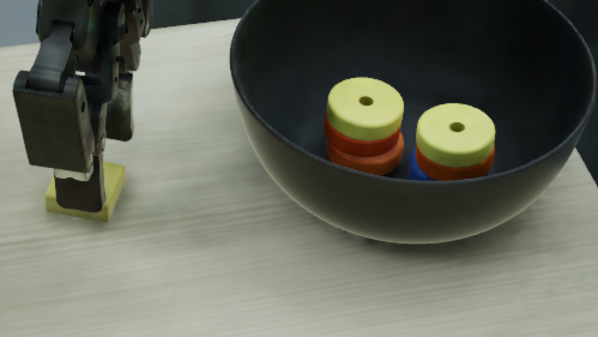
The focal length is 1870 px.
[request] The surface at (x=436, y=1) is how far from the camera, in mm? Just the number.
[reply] 943
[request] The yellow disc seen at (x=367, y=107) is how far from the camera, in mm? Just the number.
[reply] 891
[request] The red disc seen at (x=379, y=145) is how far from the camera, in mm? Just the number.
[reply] 892
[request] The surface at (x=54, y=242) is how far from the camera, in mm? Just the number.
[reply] 863
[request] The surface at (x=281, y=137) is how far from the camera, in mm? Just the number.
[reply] 825
